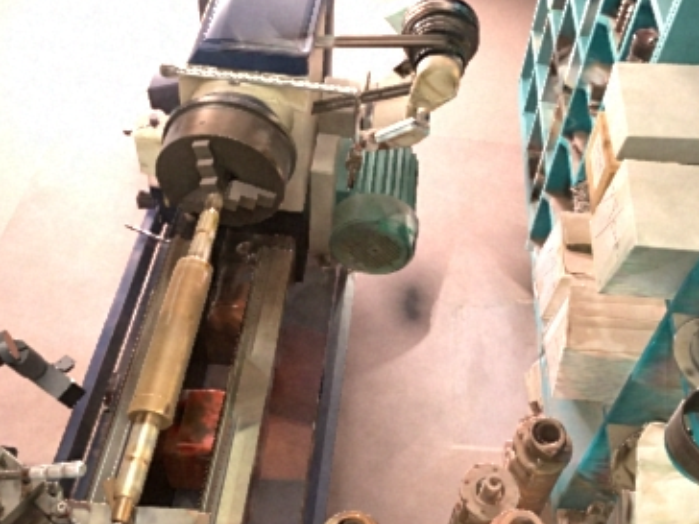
Query: Determine whether the white carton seen at (651, 248) is positioned farther from the camera than the lathe chuck seen at (248, 131). True or false?
Result: false
Query: Estimate how far from the lens point (609, 100) is. Answer in cm. No need to be exact. Spell it out.
Result: one hundred forty-seven centimetres
Query: Which is the far one, point (156, 382) or point (373, 175)?
Result: point (373, 175)
